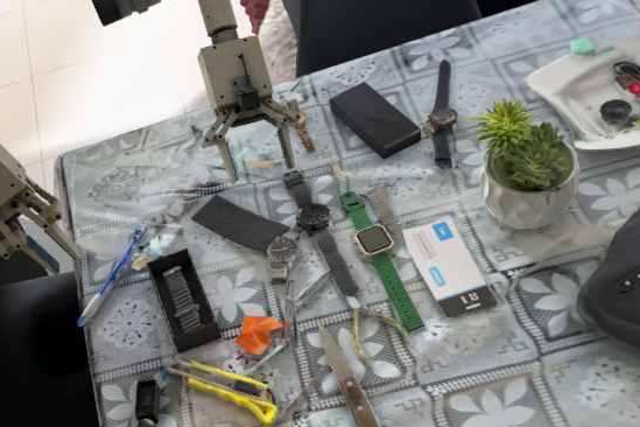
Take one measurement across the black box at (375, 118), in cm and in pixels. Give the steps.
Real span ~ 7.3 cm
Edge pixels: (359, 137), (390, 102)
Span in the image = sqrt((390 - 359)**2 + (137 - 102)**2) = 47 px
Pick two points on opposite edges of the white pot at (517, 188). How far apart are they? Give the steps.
Real span ~ 15.9 cm
Edge pixels: (514, 104), (540, 227)
Span in the image = sqrt((540 - 514)**2 + (227 - 104)**2) = 126 px
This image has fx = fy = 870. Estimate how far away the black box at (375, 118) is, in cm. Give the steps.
Depth = focal length * real span / span in the image = 870 * 7.3 / 47 = 135.1 cm
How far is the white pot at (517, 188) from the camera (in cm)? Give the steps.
Depth = focal length * real span / span in the image = 870 * 15.9 / 126 = 109.8 cm
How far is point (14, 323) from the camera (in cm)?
145.9
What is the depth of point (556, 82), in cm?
127.4
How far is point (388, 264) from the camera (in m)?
1.147
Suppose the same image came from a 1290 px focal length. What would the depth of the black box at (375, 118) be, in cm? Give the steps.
Depth = focal length * real span / span in the image = 1290 * 7.3 / 47 = 200.4 cm
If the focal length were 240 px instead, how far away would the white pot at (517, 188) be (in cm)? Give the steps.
Depth = focal length * real span / span in the image = 240 * 15.9 / 126 = 30.3 cm
